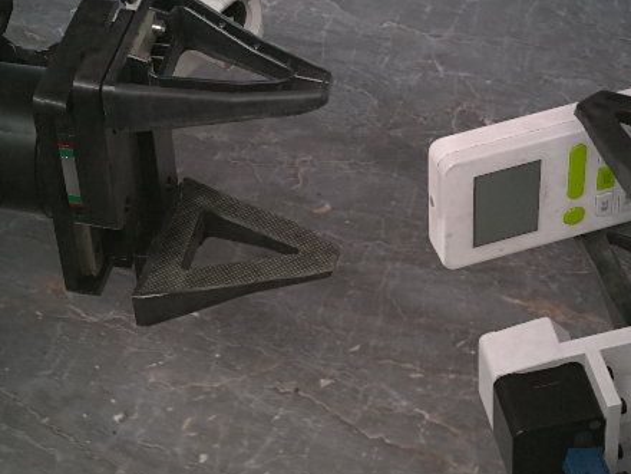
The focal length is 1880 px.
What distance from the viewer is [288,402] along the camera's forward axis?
854mm

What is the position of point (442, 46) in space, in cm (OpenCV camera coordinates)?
(6.9, -10.3, 101.8)

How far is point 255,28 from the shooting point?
0.79 m

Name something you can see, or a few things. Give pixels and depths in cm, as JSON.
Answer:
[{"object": "white remote control", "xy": [554, 196], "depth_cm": 69.7}]

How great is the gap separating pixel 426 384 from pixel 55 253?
0.663ft

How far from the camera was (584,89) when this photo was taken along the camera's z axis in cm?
98.7

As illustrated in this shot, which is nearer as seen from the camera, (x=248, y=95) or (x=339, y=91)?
(x=248, y=95)

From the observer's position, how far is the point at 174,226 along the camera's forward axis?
75.2 centimetres

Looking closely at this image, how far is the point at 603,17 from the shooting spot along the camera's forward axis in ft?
3.37

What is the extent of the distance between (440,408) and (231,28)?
0.23 metres

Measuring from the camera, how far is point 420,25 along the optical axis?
1.03 m

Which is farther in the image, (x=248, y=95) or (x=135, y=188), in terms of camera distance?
(x=135, y=188)

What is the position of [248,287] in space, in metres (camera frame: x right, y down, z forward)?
(-0.026, 0.020, 0.731)

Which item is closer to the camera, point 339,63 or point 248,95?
point 248,95

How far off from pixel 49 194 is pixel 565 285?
0.29 metres

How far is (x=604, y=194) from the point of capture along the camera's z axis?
2.310 ft

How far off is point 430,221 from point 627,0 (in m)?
0.38

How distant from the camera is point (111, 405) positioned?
85.9 cm
